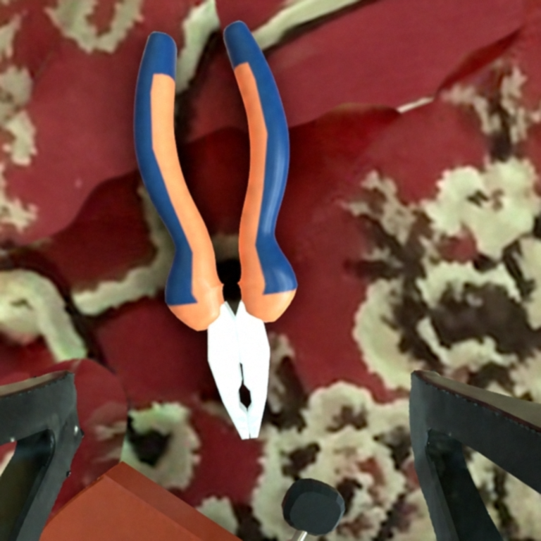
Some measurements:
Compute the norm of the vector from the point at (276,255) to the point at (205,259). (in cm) roughly 2.7 centimetres
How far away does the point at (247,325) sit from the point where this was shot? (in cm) The point at (247,325) sits about 19.3 centimetres away.
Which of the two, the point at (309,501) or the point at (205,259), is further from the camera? The point at (205,259) is more distant.
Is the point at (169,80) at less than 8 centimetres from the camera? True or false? false
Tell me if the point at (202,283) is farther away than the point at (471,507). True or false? true
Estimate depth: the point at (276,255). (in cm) Around 18.8 centimetres.
